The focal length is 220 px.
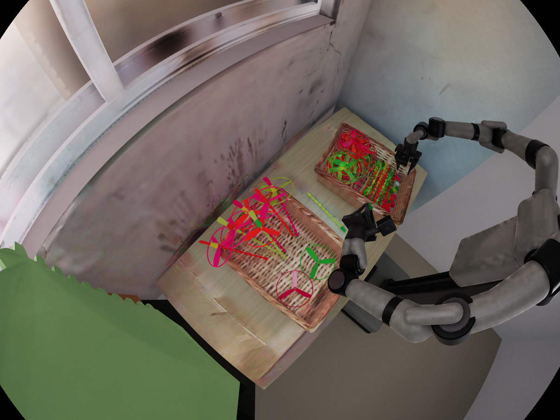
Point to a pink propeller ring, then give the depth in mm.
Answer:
(289, 291), 717 mm

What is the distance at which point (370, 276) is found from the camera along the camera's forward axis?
1283 millimetres

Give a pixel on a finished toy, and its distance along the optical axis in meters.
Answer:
(259, 194), 0.666 meters

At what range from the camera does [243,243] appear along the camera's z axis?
766mm

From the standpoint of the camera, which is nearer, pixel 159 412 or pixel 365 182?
pixel 159 412

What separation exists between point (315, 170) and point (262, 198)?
0.25m

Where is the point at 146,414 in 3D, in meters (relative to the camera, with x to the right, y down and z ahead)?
(-0.207, 0.321, 0.198)

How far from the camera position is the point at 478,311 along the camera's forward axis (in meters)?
0.24

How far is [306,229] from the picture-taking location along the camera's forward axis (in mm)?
807

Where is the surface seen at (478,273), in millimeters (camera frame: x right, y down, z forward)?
(589, 185, 460)

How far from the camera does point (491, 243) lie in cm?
44.4

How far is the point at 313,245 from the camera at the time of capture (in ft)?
2.57

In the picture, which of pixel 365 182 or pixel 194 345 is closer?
pixel 194 345

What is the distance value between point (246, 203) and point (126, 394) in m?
0.62

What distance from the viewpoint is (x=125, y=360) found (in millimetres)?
255

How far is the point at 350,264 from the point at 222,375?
48.0cm

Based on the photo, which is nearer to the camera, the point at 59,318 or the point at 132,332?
the point at 59,318

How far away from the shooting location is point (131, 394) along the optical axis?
0.21 m

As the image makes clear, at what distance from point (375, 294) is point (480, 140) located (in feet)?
2.25
